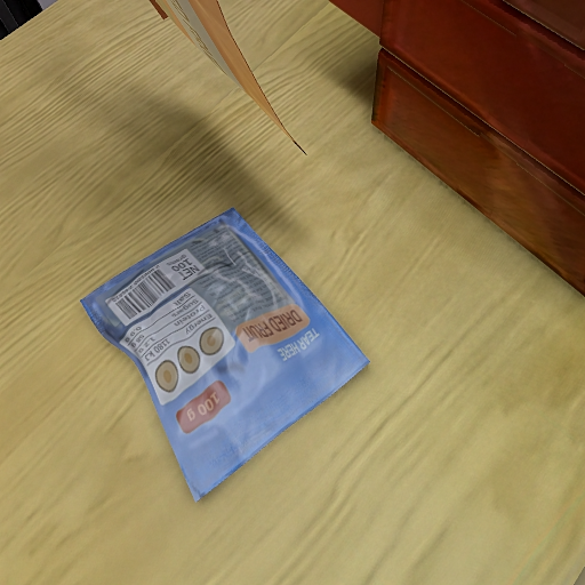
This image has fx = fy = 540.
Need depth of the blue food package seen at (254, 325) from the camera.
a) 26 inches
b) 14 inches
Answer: b
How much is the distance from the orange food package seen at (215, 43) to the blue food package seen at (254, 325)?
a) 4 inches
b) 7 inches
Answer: b
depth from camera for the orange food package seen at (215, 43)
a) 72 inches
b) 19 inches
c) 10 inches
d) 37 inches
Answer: c
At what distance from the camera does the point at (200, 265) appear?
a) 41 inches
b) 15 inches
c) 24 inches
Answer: b
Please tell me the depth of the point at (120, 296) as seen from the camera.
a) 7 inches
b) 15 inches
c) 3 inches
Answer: b
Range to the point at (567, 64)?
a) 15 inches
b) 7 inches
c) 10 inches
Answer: c
